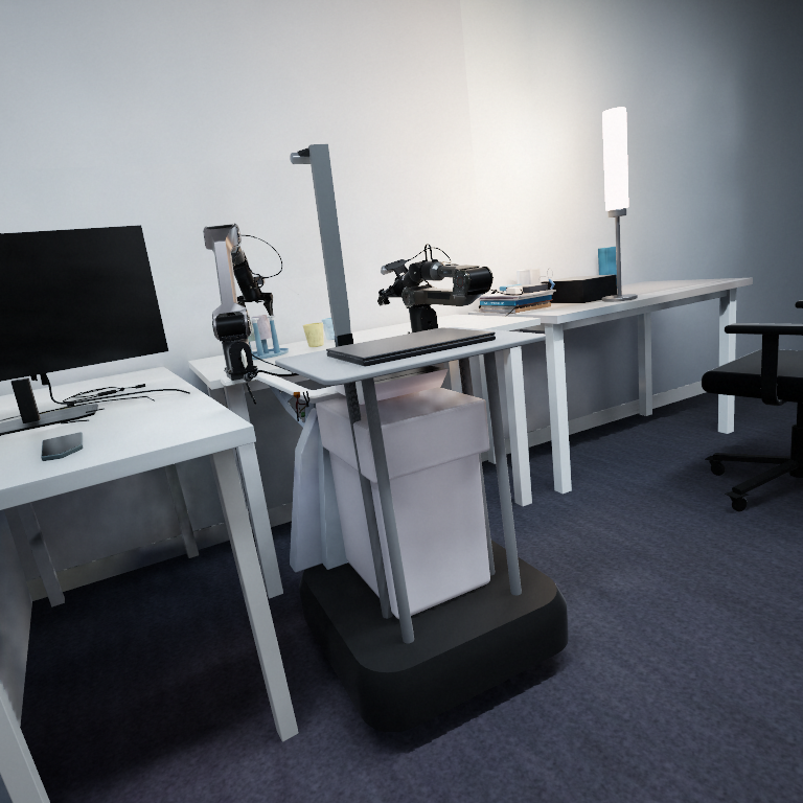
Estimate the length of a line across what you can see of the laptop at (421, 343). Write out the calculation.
Actual size ≈ 34.1 cm
Endpoints: (337, 359), (487, 331)
Size in pixels = √((487 - 337)² + (359 - 331)²) = 153 px
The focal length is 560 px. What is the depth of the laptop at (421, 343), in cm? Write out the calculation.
Depth = focal length · actual size / size in pixels = 560 · 34.1 / 153 = 124.8 cm
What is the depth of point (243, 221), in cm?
211.7
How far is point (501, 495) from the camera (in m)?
1.309
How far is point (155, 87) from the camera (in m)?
1.920
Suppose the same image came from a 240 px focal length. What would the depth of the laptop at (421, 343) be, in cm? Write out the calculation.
Depth = focal length · actual size / size in pixels = 240 · 34.1 / 153 = 53.5 cm
